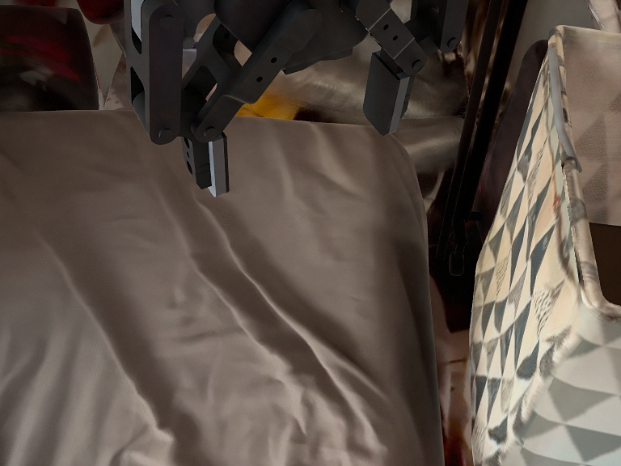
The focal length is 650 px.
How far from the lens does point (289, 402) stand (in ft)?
1.90

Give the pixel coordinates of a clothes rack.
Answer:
(492, 103)

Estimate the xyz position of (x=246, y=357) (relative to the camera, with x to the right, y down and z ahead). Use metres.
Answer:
(-0.060, 0.117, 0.609)

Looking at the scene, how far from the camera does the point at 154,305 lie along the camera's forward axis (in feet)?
2.16

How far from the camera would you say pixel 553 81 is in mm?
474

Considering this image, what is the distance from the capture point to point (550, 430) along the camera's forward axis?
471 millimetres

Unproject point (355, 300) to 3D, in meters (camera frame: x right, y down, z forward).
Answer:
(0.046, 0.069, 0.661)

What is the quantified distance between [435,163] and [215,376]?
0.57 m

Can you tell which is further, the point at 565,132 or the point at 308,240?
the point at 308,240

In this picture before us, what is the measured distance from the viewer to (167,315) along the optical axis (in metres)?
0.65

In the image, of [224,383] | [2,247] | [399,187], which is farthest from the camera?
[399,187]

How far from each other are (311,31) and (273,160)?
58.1 centimetres

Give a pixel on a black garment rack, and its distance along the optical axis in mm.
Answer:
[475,91], 887 mm

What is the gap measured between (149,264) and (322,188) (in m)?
0.22

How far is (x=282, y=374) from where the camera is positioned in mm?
595

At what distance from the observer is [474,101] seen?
2.951 feet

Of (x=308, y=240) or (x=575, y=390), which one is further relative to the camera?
(x=308, y=240)

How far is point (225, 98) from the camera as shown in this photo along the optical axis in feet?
0.81

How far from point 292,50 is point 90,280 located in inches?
19.94
